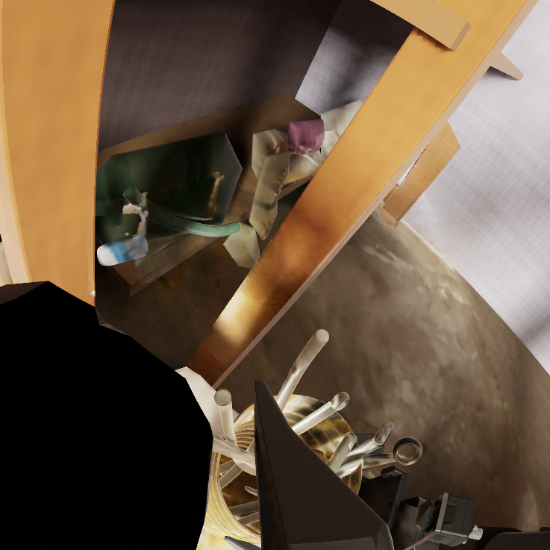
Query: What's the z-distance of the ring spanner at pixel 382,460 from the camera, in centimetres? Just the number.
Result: 21.0
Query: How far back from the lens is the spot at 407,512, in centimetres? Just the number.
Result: 22.7
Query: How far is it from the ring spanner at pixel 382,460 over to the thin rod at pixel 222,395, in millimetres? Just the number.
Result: 143
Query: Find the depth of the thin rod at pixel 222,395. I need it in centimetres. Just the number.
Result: 11.9
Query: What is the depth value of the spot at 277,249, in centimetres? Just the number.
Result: 37.4
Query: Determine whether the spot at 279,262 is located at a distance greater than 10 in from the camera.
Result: yes
